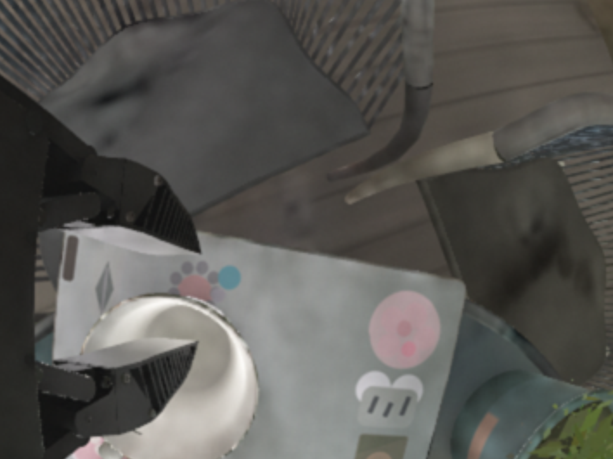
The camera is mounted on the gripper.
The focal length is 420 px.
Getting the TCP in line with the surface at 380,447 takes 8.7 cm to the right and 11.9 cm down.
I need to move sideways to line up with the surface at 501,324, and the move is 19.3 cm to the right.
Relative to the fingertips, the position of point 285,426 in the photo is lower.
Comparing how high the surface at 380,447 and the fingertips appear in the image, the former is lower.
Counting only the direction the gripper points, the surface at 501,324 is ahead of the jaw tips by 20.2 cm.
